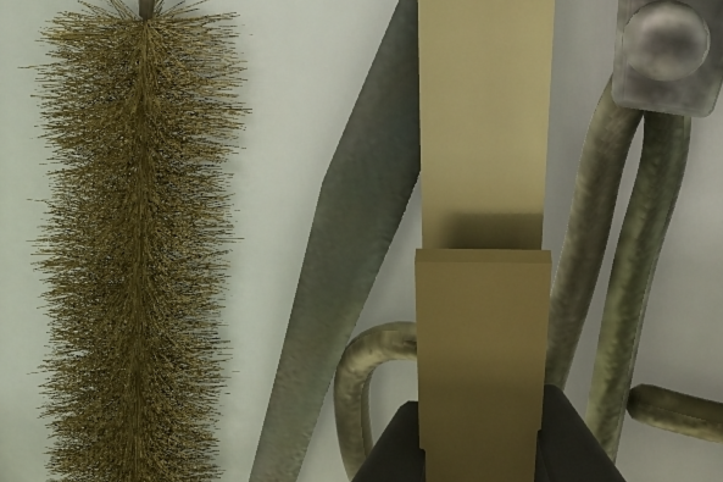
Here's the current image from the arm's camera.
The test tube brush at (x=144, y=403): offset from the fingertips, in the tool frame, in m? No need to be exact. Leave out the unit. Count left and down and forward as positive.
(0.05, 0.02, 0.02)
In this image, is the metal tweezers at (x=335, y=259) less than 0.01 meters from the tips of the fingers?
no
